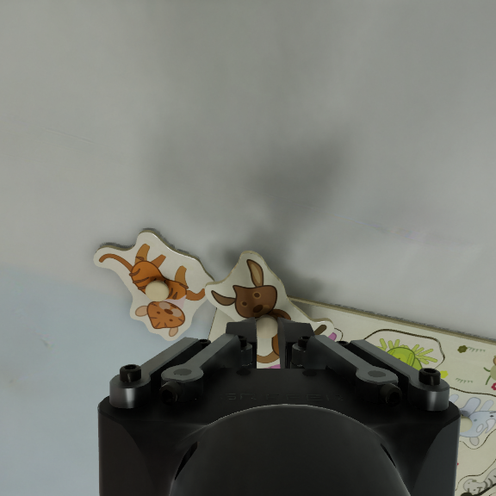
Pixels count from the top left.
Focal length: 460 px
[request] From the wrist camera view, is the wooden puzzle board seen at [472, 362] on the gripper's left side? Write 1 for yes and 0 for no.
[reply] 0
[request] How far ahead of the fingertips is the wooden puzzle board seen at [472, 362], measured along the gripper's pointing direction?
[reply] 0.045 meters
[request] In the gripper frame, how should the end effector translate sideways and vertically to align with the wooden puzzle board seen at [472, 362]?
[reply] right by 0.131 meters, then down by 0.040 meters
